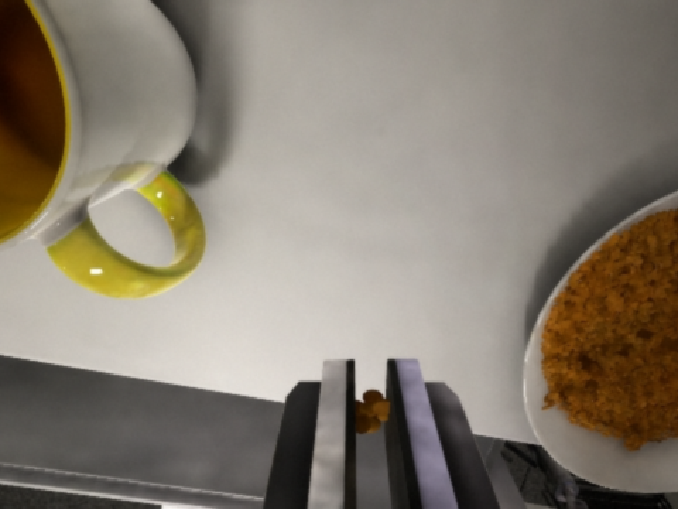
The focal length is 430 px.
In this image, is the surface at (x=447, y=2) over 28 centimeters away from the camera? No
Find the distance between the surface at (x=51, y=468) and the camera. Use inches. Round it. The surface at (x=51, y=468) sits about 14 inches away.
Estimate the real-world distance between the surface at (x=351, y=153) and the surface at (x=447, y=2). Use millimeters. My estimate is 71 millimeters.
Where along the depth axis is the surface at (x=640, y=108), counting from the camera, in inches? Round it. 8 inches.
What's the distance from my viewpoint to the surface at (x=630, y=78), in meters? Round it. It's 0.19 meters away.
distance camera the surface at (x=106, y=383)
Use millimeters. Somewhere near 453 millimeters.
